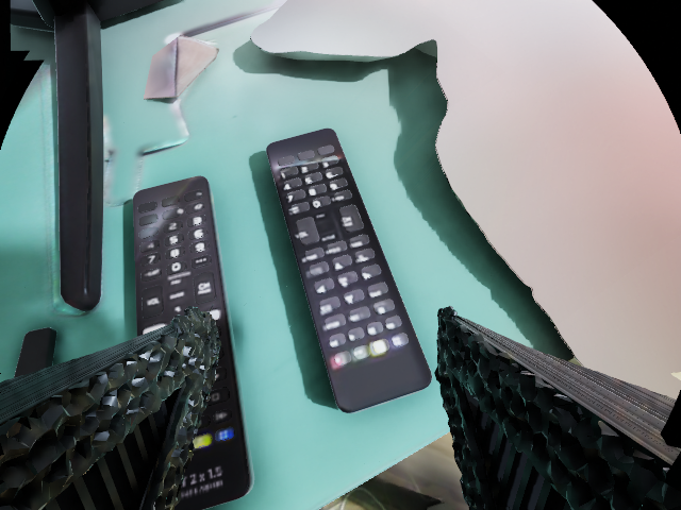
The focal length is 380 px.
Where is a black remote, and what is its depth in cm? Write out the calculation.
Location: (335, 279)
Edge pixels: (302, 281), (384, 254)
Span in the image = sqrt((384 - 302)^2 + (281 - 254)^2) = 86 px
Real span: about 4.5 cm
Depth = focal length * real span / span in the image = 380 * 4.5 / 86 = 19.9 cm
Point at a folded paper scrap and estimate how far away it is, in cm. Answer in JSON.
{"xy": [183, 53], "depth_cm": 30.4}
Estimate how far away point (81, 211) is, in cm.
22.3
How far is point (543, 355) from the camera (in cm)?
6.5
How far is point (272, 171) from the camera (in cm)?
22.9
